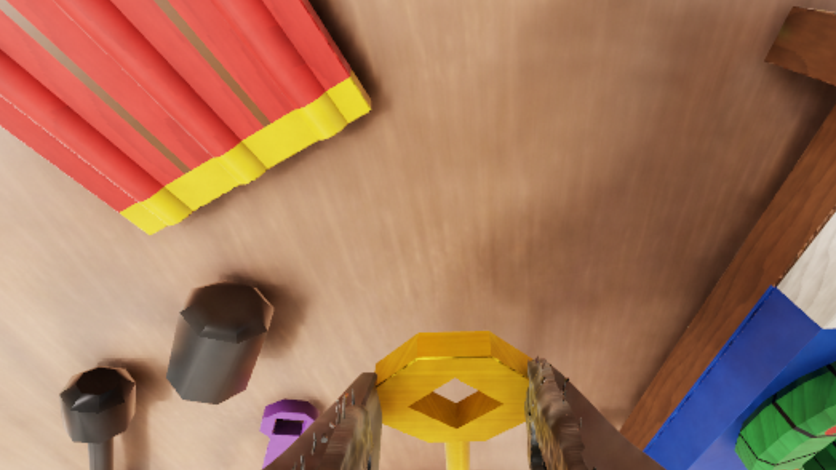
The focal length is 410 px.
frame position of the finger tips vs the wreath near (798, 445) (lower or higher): Higher
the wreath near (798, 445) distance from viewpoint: 4.5 inches
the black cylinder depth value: 4.2 inches
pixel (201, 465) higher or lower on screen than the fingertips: Lower
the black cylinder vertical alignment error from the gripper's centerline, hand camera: Up 0.2 inches
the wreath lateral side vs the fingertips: Right
